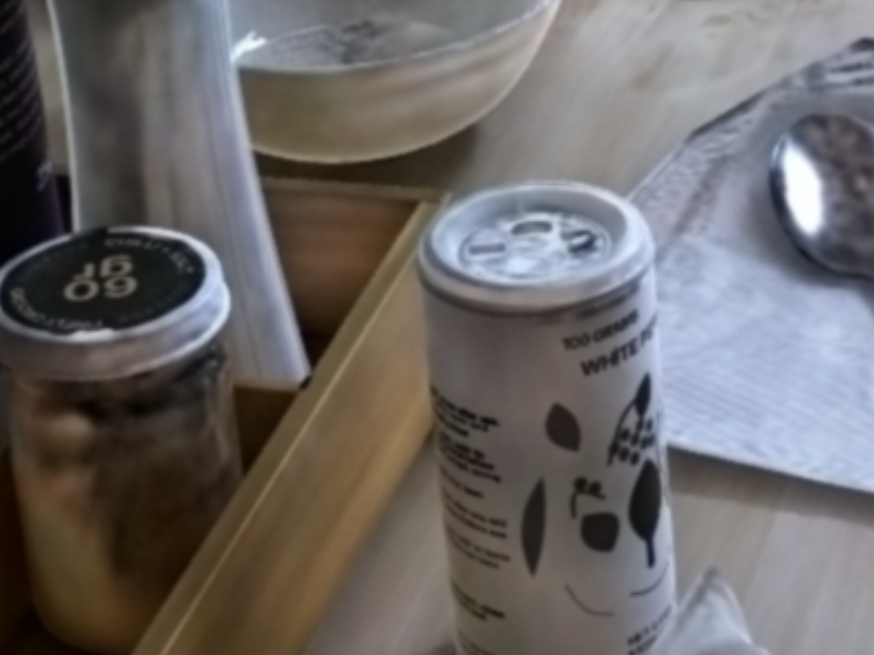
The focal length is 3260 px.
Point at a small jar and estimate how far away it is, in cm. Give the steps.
Location: (130, 300)
Edge pixels: (11, 460), (236, 417)
Size in pixels = sqrt((236 - 11)^2 + (460 - 417)^2) = 229 px
Real size: about 5.1 cm
Depth = focal length * real size / size in pixels = 3260 * 5.1 / 229 = 72.6 cm
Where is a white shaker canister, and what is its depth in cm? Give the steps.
Location: (501, 349)
Edge pixels: (436, 463), (665, 449)
Size in pixels = sqrt((665 - 436)^2 + (463 - 449)^2) = 229 px
Real size: about 5.0 cm
Depth = focal length * real size / size in pixels = 3260 * 5.0 / 229 = 71.2 cm
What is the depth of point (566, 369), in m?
0.683
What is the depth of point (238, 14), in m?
1.032
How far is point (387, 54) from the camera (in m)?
1.031
